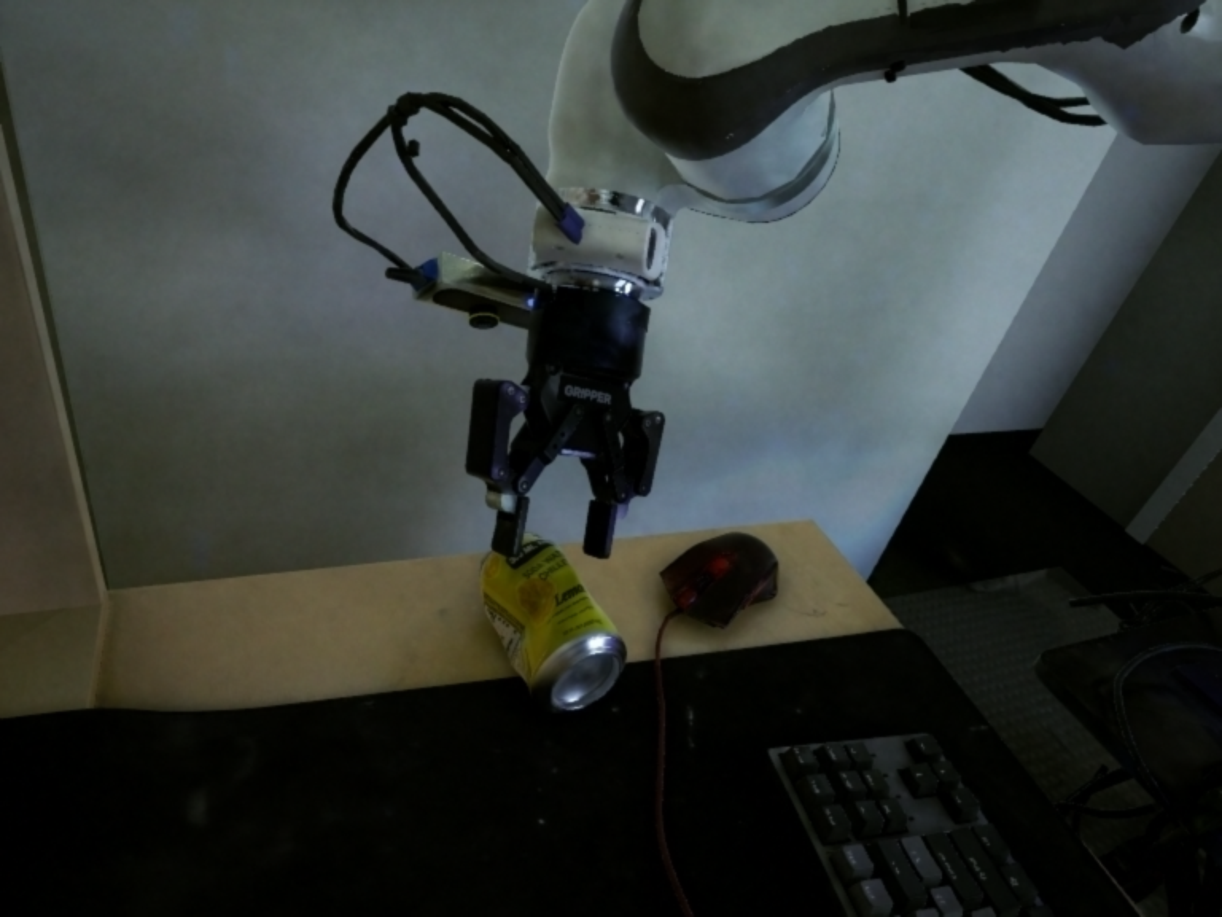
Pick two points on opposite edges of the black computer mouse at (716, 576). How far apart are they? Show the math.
Actual size ≈ 6.6 cm
Opposite edges: (696, 544), (739, 612)
Size in the image = sqrt((739 - 696)^2 + (612 - 544)^2) = 80 px
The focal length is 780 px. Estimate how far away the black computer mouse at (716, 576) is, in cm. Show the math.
Distance = focal length * actual size / size in the image = 780 * 6.6 / 80 = 64.3 cm
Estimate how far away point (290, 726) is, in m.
0.453
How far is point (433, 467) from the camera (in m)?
0.956
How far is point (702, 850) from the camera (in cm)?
44.7
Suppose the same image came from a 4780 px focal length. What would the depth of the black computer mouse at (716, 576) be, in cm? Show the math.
Distance = focal length * actual size / size in the image = 4780 * 6.6 / 80 = 394.4 cm
